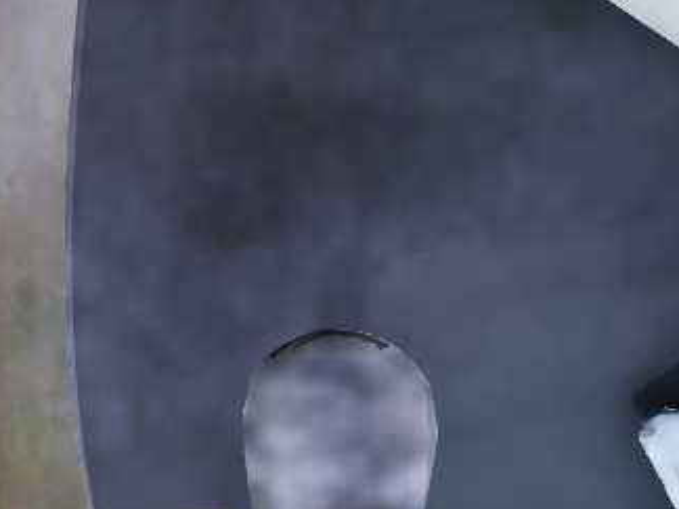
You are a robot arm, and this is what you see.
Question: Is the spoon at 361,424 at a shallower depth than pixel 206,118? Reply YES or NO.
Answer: YES

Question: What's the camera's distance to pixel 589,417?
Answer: I'd estimate 7.1 inches.

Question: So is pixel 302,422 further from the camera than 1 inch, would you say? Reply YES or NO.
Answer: YES

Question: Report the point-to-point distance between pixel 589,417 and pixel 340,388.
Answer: Close to 4.9 inches.

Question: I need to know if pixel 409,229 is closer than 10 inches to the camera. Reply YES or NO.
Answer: YES

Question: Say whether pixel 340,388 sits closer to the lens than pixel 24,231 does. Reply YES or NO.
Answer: YES

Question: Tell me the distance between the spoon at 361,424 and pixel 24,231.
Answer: Best guess: 38.6 inches.

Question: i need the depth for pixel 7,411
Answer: I'd say 44.4 inches.

